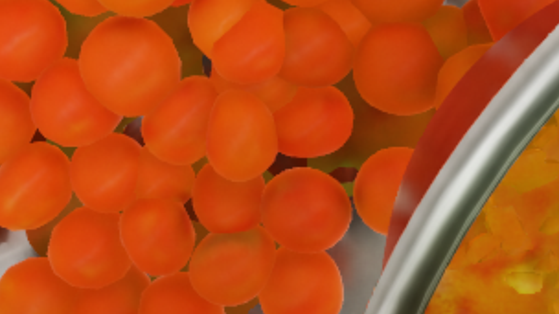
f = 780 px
**Question:** Give me the depth of point 192,140. Answer in millimeters. Digits only.
**Answer:** 249

**Question:** For this image, determine the depth of point 510,100. Answer in millimeters. Digits only.
**Answer:** 64

**Question:** What distance is point 39,265 from the camera at? Answer in millimeters. Digits only.
**Answer:** 273

**Question:** What's the front-to-back distance from point 512,303 to point 96,171, relative to the camera? Answer in millimeters. Digits only.
**Answer:** 117

**Question:** In this image, which is closer: point 433,265 or point 353,15?
**Answer:** point 433,265

**Question:** Between point 192,140 and point 433,265, how far is it? Answer in millimeters. Digits only.
**Answer:** 186

